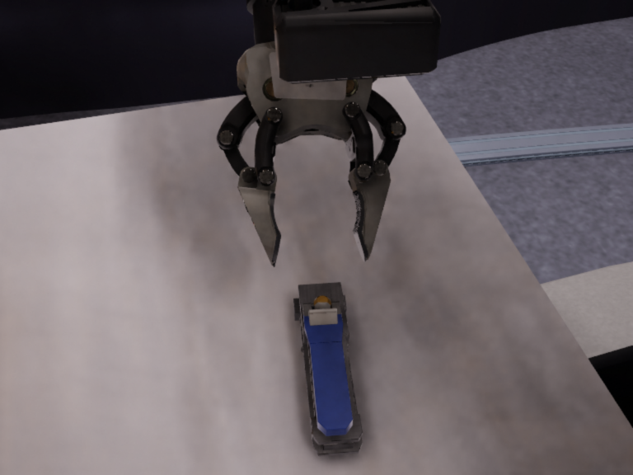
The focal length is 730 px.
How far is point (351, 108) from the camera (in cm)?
39.1
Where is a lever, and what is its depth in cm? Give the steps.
Position in the image: (327, 356)
Edge pixels: (312, 370), (345, 366)
Apparent span = √((345 − 312)² + (370 − 366)²) = 33 px
True span ≈ 1.8 cm
Depth = focal length × true span ÷ apparent span = 730 × 1.8 ÷ 33 = 39.8 cm
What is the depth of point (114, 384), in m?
0.42
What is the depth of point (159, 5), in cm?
157.4
